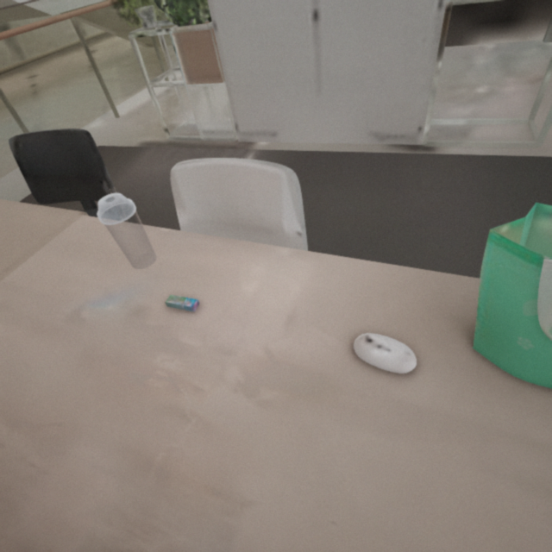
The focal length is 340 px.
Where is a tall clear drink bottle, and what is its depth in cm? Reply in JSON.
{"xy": [140, 241], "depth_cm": 90.5}
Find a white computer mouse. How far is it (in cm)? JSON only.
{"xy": [387, 359], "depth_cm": 63.6}
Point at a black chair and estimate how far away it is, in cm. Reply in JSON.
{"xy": [75, 165], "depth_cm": 168.6}
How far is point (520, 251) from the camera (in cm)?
50.0
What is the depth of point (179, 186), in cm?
112.5
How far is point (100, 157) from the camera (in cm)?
160.5
